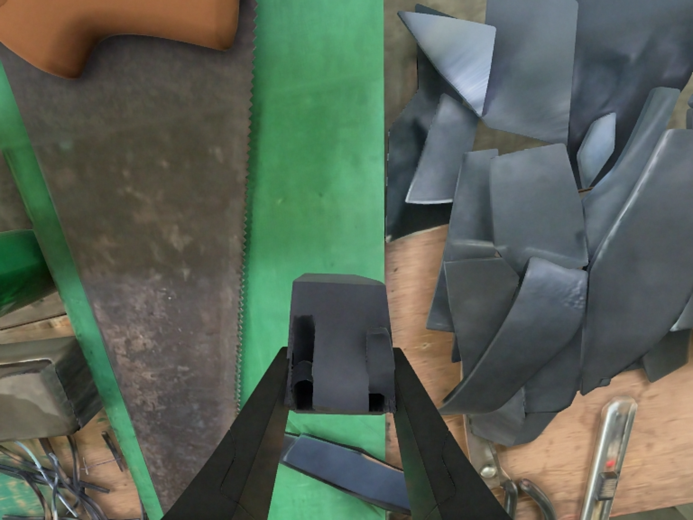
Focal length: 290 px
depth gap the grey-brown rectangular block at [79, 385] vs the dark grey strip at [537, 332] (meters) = 0.056
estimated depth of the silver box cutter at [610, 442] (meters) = 0.255
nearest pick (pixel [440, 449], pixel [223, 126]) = pixel [440, 449]
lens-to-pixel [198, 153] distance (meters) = 0.173
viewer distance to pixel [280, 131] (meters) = 0.174
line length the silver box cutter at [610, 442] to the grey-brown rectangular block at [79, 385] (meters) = 0.433
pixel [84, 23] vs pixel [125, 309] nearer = pixel [84, 23]
